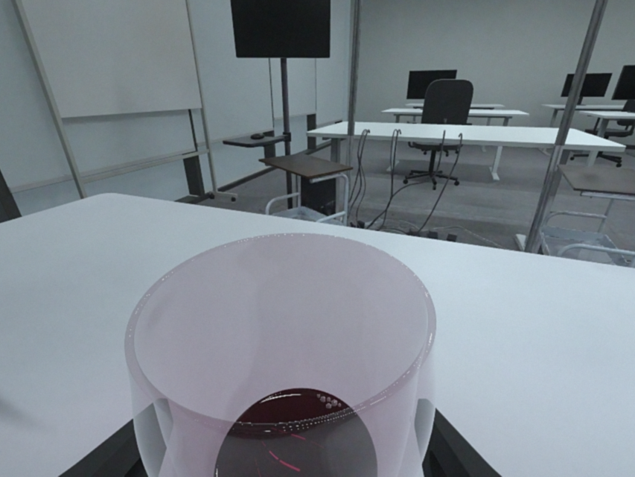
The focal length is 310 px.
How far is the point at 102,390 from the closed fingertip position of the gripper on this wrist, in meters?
0.255

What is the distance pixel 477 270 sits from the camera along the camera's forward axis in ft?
1.484

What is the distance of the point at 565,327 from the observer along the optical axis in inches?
13.45

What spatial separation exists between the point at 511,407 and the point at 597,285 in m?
0.281

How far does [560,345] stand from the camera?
0.318 meters

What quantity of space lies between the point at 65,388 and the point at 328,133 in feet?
6.085

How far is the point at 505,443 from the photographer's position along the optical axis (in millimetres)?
230

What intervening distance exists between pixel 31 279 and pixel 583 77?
6.387 feet

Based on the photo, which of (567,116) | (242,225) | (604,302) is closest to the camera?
(604,302)

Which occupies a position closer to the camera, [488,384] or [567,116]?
[488,384]

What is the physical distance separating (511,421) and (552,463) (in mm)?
33

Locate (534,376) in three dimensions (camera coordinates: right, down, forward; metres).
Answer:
(0.201, 0.127, 0.284)

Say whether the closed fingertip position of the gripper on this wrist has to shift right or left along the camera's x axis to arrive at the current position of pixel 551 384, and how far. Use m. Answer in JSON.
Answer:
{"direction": "right", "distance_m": 0.220}

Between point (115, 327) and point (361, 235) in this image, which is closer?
point (115, 327)

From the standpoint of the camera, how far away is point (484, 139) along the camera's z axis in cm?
166.8

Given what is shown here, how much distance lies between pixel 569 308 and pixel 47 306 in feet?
2.094

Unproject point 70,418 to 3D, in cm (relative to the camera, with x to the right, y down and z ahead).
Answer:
(-20.0, 14.5, 25.2)

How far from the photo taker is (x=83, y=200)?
76.1 cm

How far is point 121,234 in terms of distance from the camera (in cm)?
57.6

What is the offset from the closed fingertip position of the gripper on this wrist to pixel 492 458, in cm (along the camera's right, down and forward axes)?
(13.4, 9.6, 10.9)

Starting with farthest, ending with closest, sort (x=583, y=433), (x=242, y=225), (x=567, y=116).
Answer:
1. (x=567, y=116)
2. (x=242, y=225)
3. (x=583, y=433)

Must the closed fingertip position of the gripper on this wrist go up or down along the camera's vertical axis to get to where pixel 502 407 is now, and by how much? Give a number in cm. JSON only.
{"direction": "down", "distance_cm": 7.9}

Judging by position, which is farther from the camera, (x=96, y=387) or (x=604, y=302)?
(x=604, y=302)

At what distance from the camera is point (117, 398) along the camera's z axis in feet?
0.879

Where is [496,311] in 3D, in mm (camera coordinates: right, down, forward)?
(215, 87, 367)

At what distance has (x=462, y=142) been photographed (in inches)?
65.59

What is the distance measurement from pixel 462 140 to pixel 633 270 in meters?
1.384
